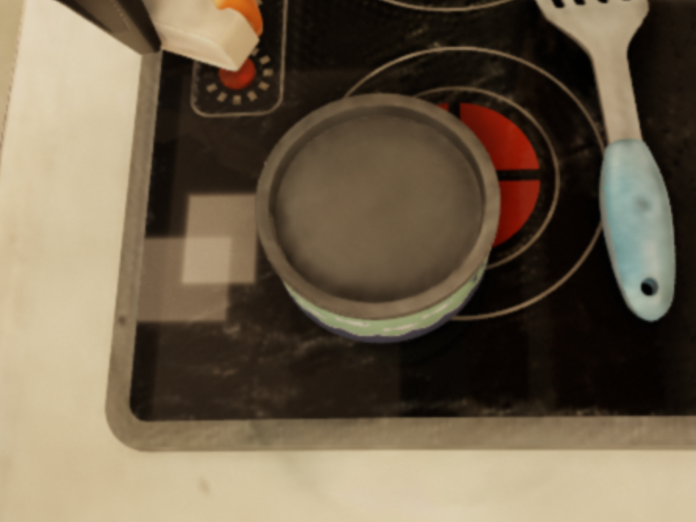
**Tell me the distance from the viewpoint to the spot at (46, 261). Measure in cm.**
27.8 cm

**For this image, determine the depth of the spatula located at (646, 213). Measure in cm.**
25.1 cm

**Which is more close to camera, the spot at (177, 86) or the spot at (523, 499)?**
the spot at (523, 499)

